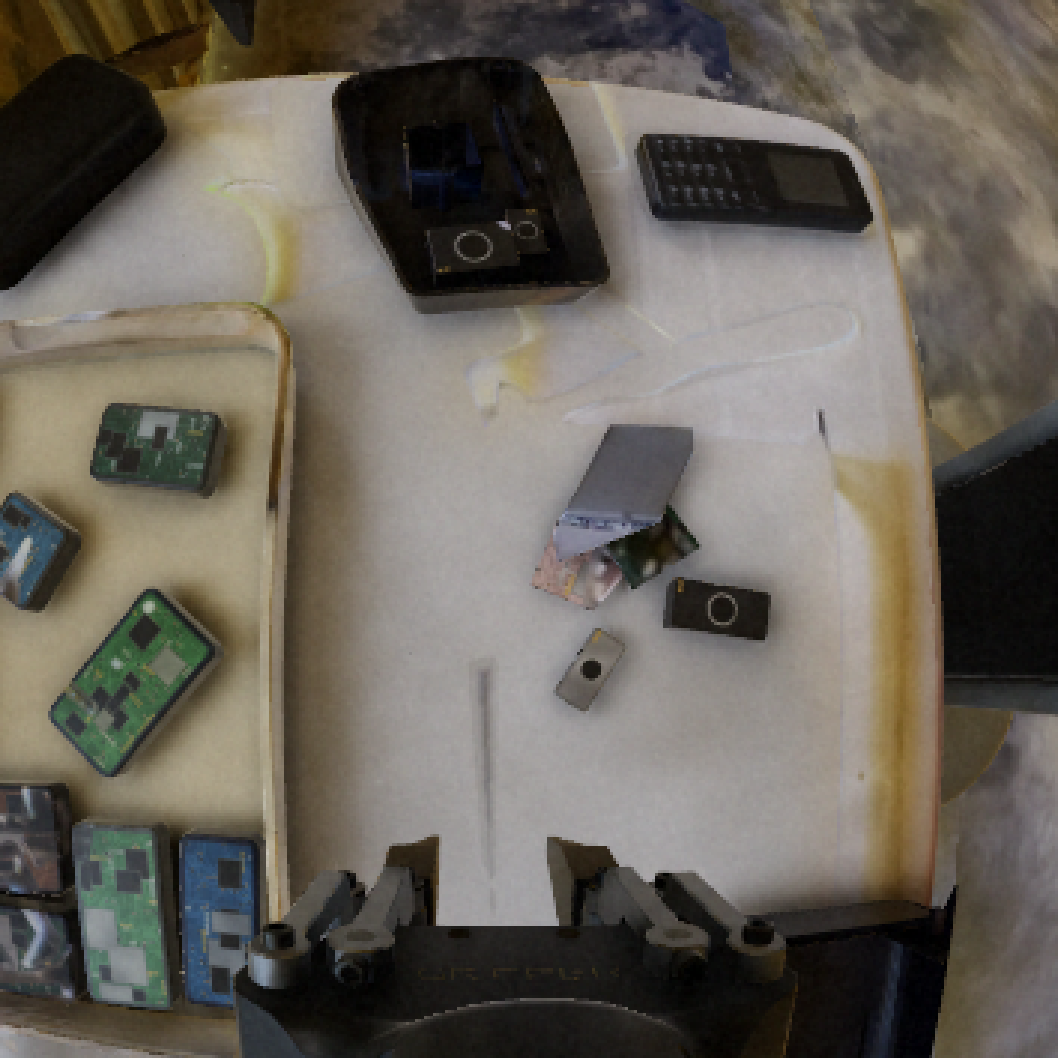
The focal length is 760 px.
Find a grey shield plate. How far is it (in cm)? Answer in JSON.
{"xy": [611, 494], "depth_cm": 29.9}
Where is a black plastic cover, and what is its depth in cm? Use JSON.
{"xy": [485, 153], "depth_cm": 30.6}
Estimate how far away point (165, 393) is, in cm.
29.8
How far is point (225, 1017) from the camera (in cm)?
28.4
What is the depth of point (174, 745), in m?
0.29
